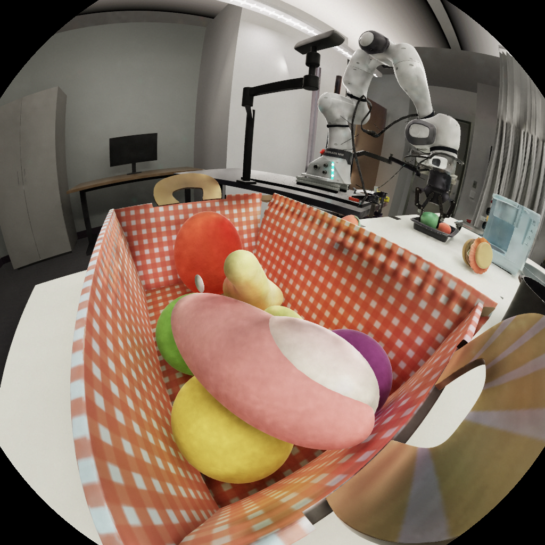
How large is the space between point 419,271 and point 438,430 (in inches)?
4.98

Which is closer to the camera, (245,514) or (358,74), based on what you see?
(245,514)

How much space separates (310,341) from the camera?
0.217 feet

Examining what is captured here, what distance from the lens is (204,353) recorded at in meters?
0.070

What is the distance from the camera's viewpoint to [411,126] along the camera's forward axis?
47.6 cm

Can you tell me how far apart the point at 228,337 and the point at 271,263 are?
177 millimetres

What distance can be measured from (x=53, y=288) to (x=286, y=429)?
347 millimetres

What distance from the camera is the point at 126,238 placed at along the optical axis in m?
0.188

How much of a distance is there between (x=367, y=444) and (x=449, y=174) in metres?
0.721

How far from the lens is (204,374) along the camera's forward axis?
67 mm

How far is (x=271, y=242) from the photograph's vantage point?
0.812ft

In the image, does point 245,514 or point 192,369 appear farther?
point 192,369

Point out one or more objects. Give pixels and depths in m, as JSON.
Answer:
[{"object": "black tray", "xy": [418, 227], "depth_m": 0.580}, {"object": "light blue machine", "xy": [509, 248], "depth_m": 0.385}, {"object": "pink toy food", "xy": [282, 366], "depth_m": 0.060}, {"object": "toy hamburger", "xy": [479, 248], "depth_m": 0.340}]

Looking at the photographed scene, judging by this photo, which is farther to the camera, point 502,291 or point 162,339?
point 502,291

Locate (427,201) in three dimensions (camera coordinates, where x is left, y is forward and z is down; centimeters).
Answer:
(-46.9, 53.7, -21.3)

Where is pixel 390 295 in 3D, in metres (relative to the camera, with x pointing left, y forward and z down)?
(-0.080, 0.137, 0.015)

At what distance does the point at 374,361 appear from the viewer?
0.095 m

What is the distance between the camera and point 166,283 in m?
0.223
